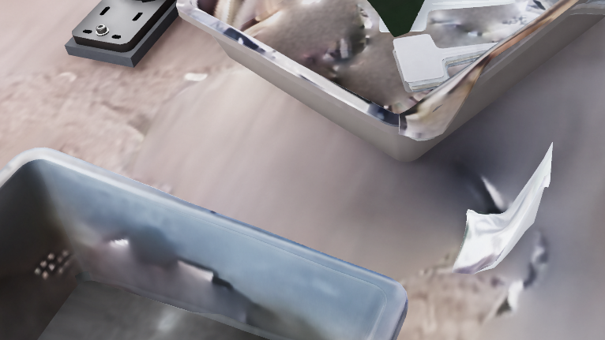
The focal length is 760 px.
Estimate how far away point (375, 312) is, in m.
0.470
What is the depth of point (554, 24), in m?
0.588
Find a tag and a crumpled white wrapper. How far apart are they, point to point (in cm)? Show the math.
Tag: at (437, 3), depth: about 56.5 cm
Crumpled white wrapper: at (483, 244), depth: about 53.8 cm
Difference in the image plane: about 18.0 cm
Depth difference = 56.5 - 53.8 = 2.7 cm
Total distance = sqrt(difference in the image plane^2 + depth difference^2) = sqrt(18.0^2 + 2.7^2) = 18.2 cm
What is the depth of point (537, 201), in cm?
52.6
